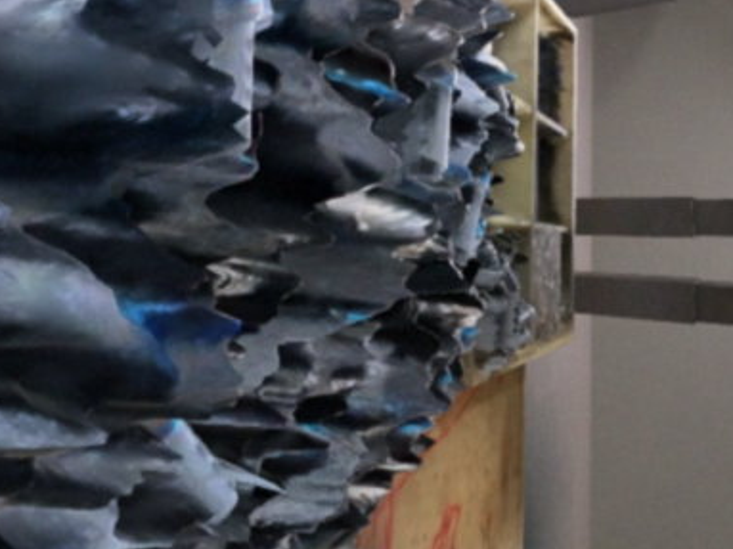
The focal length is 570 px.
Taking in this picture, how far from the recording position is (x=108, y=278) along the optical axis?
0.12m

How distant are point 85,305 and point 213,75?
0.05 m

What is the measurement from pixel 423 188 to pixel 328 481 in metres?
0.09

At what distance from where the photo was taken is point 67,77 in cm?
9.8

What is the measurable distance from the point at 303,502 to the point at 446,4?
0.490 feet

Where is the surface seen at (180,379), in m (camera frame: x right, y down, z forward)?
(-0.036, 0.019, 0.123)

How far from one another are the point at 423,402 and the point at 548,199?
0.976 ft

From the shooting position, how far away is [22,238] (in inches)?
4.43

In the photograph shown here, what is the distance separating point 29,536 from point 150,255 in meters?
0.07

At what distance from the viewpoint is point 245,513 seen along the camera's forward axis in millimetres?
168

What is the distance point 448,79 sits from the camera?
0.15m

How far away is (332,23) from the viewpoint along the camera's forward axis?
11.8 centimetres

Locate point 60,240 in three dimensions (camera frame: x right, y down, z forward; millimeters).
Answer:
(-59, -9, 119)

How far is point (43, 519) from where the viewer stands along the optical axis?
145 mm

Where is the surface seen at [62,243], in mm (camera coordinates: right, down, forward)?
(-59, -8, 119)

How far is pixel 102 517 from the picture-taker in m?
0.14

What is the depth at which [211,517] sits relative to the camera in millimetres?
156
